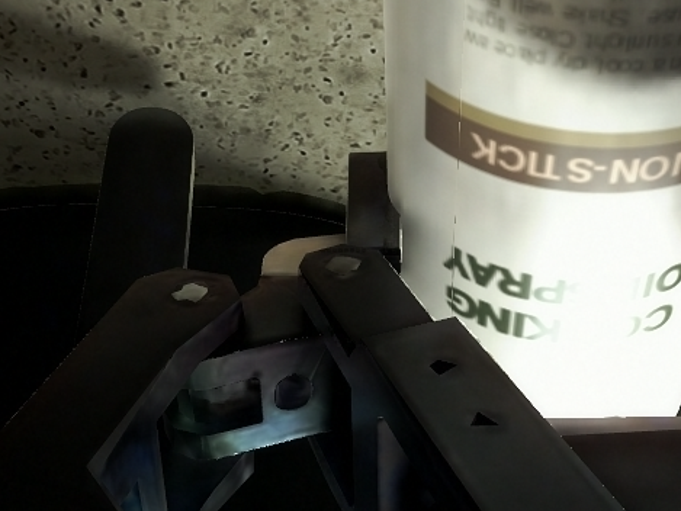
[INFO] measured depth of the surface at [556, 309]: 13.0cm.
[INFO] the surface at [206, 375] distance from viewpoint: 11.7cm.
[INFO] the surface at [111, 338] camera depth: 10.9cm.
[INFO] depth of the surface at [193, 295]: 11.7cm.
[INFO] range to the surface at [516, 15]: 10.1cm.
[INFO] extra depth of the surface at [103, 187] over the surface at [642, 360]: 21.7cm.
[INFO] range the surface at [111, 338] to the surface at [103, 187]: 25.7cm.
